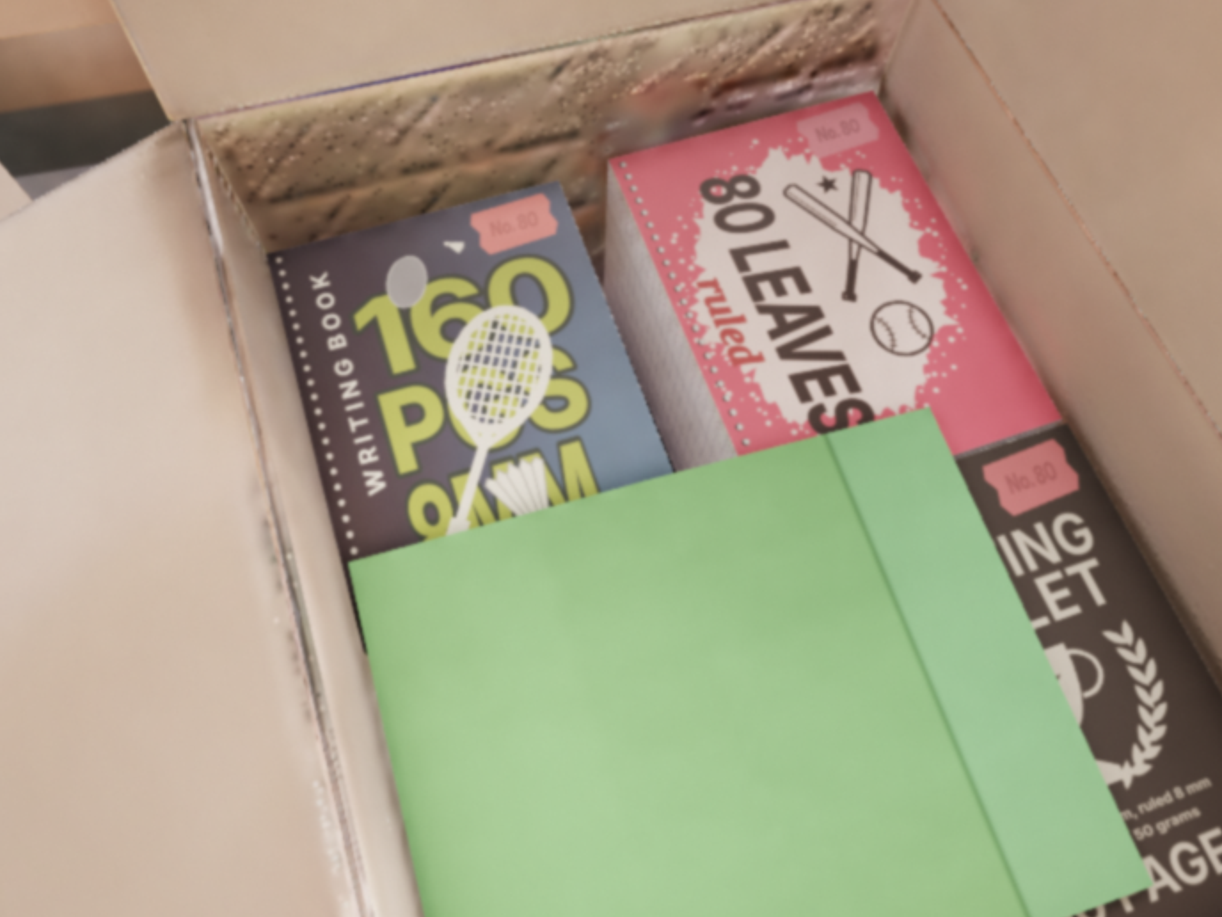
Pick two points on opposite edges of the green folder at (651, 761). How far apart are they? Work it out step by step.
Actual size ≈ 25.9 cm
Edge pixels: (410, 848), (1031, 625)
Apparent size = √((1031 − 410)² + (848 − 625)²) = 660 px
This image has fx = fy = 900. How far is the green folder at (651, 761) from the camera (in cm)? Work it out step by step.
Distance from the camera = focal length × actual size ÷ apparent size = 900 × 25.9 ÷ 660 = 35.3 cm
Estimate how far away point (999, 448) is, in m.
0.395
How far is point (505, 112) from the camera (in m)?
0.402
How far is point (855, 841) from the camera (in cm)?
33.3
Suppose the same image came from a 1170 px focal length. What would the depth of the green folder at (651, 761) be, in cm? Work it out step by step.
Distance from the camera = focal length × actual size ÷ apparent size = 1170 × 25.9 ÷ 660 = 45.9 cm
